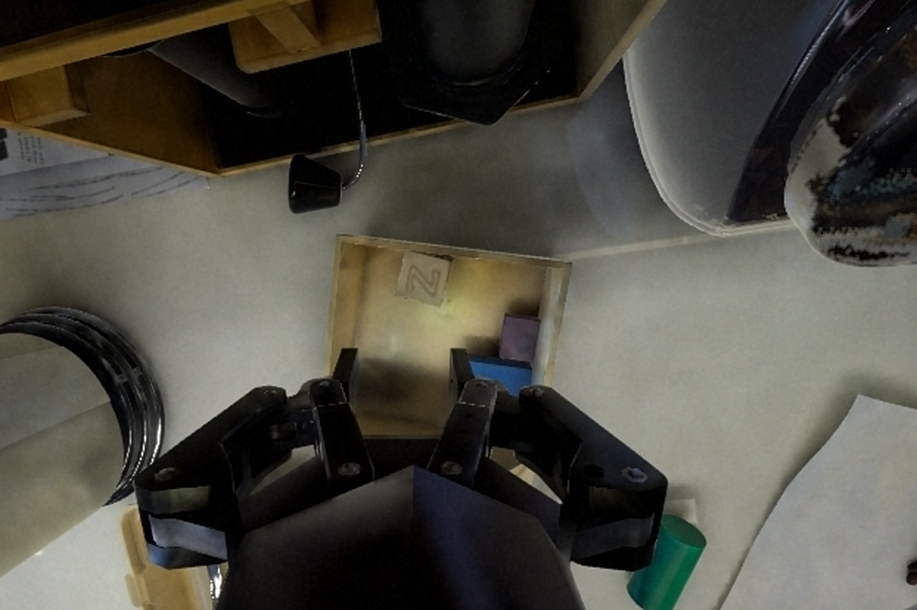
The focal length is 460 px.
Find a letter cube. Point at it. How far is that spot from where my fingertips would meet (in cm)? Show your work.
Where the fingertips would meet: at (404, 365), depth ~ 21.8 cm
Letter cube: at (428, 270), depth ~ 28.5 cm
Ahead = object depth - fingertip depth = 28.5 - 21.8 = 6.7 cm
Right of the fingertips ~ 1.4 cm
Down from the fingertips ~ -5.1 cm
Straight-line distance = sqrt(ahead**2 + right**2 + down**2) = sqrt(6.7**2 + 1.4**2 + (-5.1)**2) = 8.5 cm
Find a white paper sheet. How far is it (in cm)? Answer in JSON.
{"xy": [818, 551], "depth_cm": 30.9}
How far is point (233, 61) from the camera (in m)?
0.217
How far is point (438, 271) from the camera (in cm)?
28.5
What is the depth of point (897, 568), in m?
0.306
